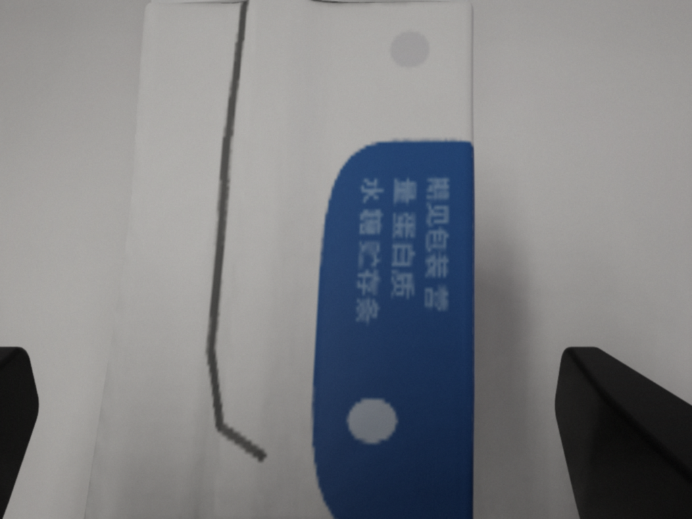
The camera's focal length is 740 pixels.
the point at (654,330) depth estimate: 182 mm
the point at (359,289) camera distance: 77 mm
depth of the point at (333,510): 71 mm
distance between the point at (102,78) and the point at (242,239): 144 mm
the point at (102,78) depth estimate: 202 mm
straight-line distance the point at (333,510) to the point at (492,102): 150 mm
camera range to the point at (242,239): 79 mm
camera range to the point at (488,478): 173 mm
